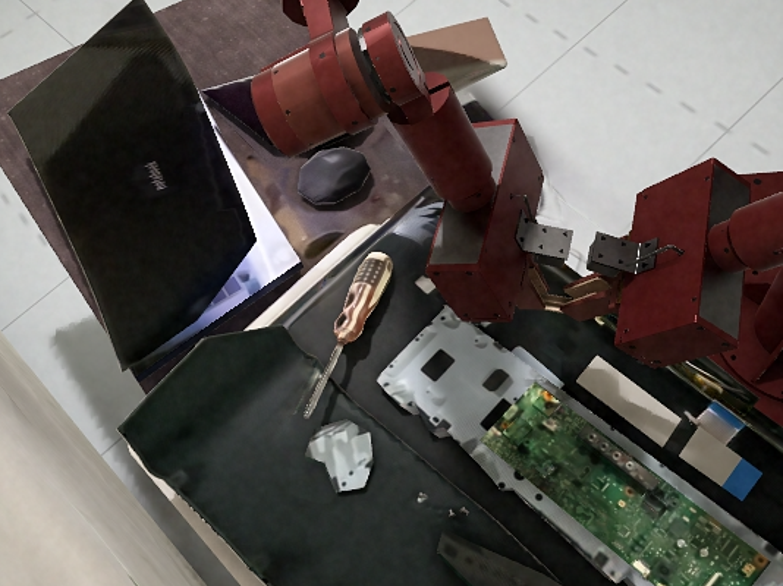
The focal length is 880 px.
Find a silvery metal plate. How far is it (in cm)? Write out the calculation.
Position in the image: (459, 372)
Edge pixels: (549, 524), (621, 433)
Apparent span = sqrt((621 - 549)^2 + (524 - 433)^2) = 116 px
True span: about 10.6 cm
Depth = focal length * true span / apparent span = 880 * 10.6 / 116 = 80.4 cm
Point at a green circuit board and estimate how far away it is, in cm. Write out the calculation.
Position in the image: (538, 449)
Edge pixels: (596, 537), (650, 469)
Apparent span = sqrt((650 - 596)^2 + (537 - 469)^2) = 87 px
True span: about 7.4 cm
Depth = focal length * true span / apparent span = 880 * 7.4 / 87 = 74.9 cm
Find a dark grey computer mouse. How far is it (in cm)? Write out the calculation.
Position in the image: (329, 166)
Edge pixels: (299, 175), (368, 175)
Apparent span = 368 - 299 = 69 px
True span: about 9.6 cm
Depth = focal length * true span / apparent span = 880 * 9.6 / 69 = 122.4 cm
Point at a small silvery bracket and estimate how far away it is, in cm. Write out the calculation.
Position in the image: (342, 465)
Edge pixels: (334, 422), (344, 491)
Apparent span = sqrt((344 - 334)^2 + (491 - 422)^2) = 70 px
True span: about 6.7 cm
Depth = focal length * true span / apparent span = 880 * 6.7 / 70 = 84.2 cm
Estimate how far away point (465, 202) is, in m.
0.648
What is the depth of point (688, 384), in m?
0.814
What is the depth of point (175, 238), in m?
1.029
